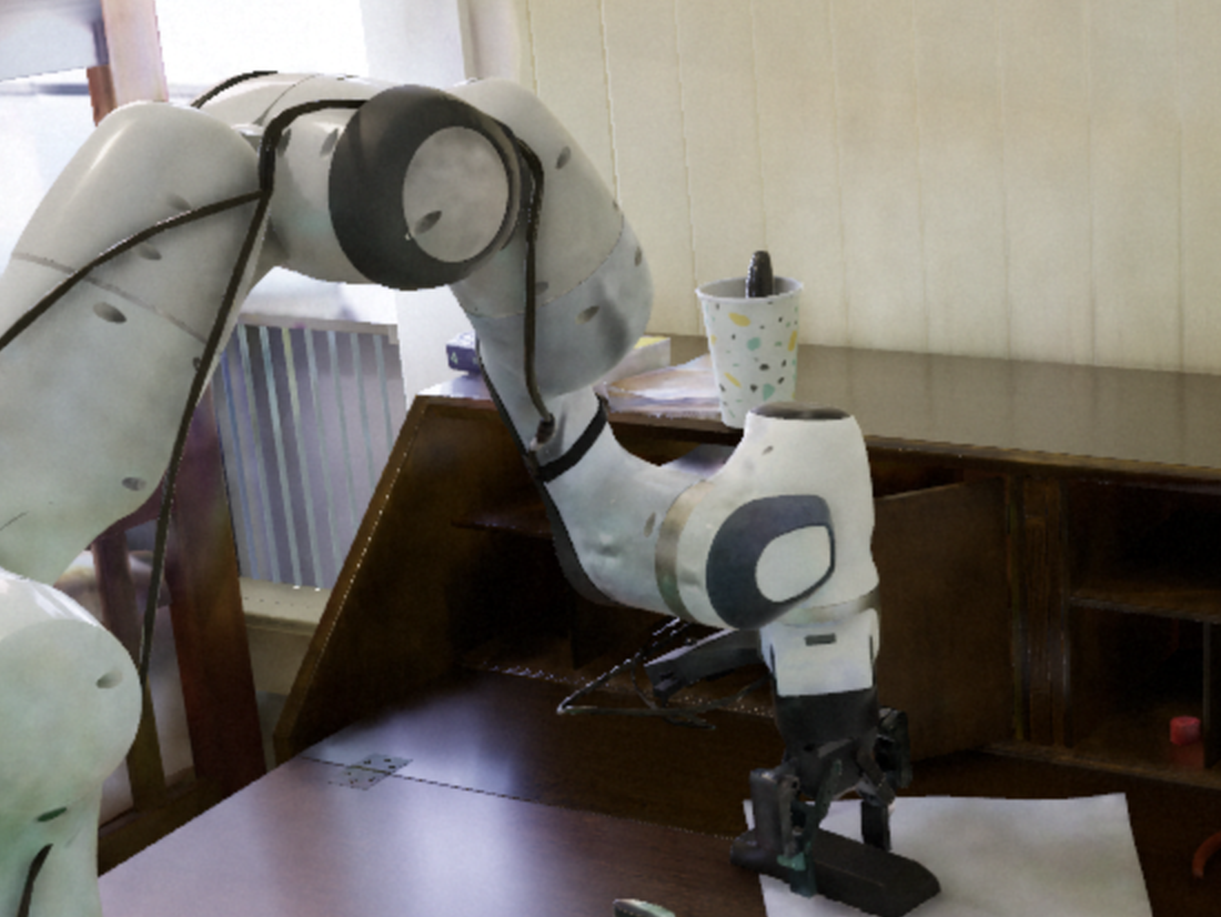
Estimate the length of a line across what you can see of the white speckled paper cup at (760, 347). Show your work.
Physical span ≈ 7.0 cm
Edge pixels: (712, 357), (796, 340)
Apparent span = sqrt((796 - 712)^2 + (357 - 340)^2) = 86 px
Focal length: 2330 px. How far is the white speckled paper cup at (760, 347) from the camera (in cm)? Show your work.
Depth = focal length * physical span / apparent span = 2330 * 7.0 / 86 = 189.7 cm
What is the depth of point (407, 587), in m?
2.076
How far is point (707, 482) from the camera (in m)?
1.519
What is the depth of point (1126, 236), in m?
2.031
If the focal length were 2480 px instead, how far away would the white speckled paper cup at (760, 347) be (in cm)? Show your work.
Depth = focal length * physical span / apparent span = 2480 * 7.0 / 86 = 201.9 cm
